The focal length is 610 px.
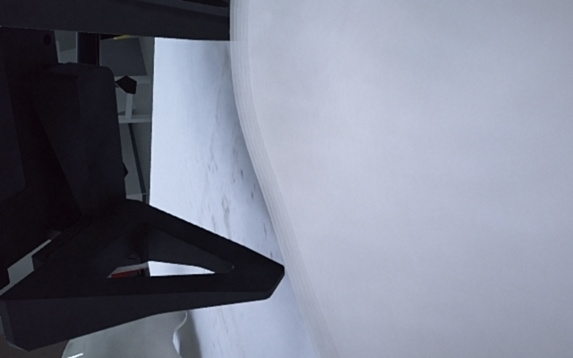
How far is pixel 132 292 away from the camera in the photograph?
172 mm

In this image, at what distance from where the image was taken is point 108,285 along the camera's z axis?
0.176 m

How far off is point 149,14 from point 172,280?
0.254 ft

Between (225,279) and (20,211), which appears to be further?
(20,211)

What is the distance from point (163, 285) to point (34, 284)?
39mm

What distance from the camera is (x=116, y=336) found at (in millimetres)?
392

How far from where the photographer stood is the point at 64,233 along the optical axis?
205 millimetres

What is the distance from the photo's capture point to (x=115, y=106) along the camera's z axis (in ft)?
0.701

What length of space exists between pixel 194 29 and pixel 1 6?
0.043 metres

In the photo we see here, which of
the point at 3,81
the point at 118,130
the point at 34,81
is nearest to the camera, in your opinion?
the point at 3,81

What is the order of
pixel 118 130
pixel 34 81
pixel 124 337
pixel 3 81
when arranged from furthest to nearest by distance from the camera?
1. pixel 124 337
2. pixel 118 130
3. pixel 34 81
4. pixel 3 81

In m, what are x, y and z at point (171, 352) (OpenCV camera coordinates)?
(-0.074, 0.111, 0.390)

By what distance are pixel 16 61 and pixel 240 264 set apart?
0.098 meters

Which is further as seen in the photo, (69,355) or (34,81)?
(69,355)

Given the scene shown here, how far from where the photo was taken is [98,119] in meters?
0.206

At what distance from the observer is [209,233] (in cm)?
20.2

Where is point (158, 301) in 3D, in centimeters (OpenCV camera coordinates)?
(-3.6, 3.5, 17.2)

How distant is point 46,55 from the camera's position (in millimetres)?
208

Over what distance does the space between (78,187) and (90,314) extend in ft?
0.175

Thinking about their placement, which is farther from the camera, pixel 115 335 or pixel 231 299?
pixel 115 335

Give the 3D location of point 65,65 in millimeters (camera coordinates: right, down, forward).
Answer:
(-74, -38, 204)

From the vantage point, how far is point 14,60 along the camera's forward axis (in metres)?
0.195

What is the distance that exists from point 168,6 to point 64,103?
7.5 centimetres
